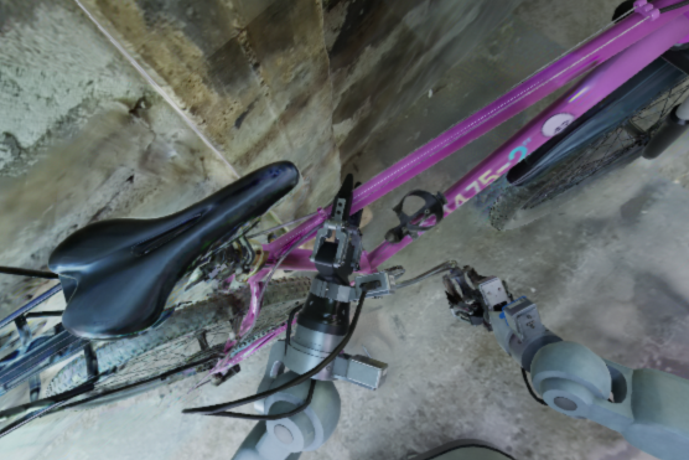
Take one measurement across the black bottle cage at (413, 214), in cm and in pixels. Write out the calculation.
Actual size ≈ 13.9 cm
Edges: (384, 236), (442, 194)
Apparent size = √((442 - 384)² + (236 - 194)²) = 72 px
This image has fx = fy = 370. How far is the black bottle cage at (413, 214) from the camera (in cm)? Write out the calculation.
Distance = focal length × actual size / apparent size = 370 × 13.9 / 72 = 71.4 cm
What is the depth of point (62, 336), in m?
0.46
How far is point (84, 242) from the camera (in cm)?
36.4
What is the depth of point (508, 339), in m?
0.62
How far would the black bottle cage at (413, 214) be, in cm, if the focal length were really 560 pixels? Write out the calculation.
Distance = focal length × actual size / apparent size = 560 × 13.9 / 72 = 108.1 cm
